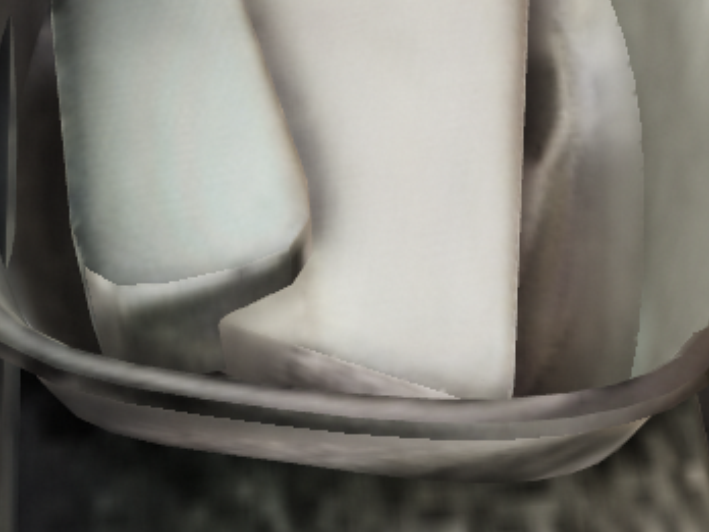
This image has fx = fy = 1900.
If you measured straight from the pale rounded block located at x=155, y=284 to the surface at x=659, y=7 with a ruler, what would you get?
The direct distance between the pale rounded block located at x=155, y=284 and the surface at x=659, y=7 works out to 6.7cm.
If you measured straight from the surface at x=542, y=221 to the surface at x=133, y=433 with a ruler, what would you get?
The direct distance between the surface at x=542, y=221 and the surface at x=133, y=433 works out to 5.1cm.
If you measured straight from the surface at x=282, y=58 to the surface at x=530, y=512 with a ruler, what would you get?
The direct distance between the surface at x=282, y=58 and the surface at x=530, y=512 works out to 5.5cm.
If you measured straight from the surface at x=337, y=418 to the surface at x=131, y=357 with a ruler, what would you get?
The direct distance between the surface at x=337, y=418 and the surface at x=131, y=357 works out to 3.3cm.
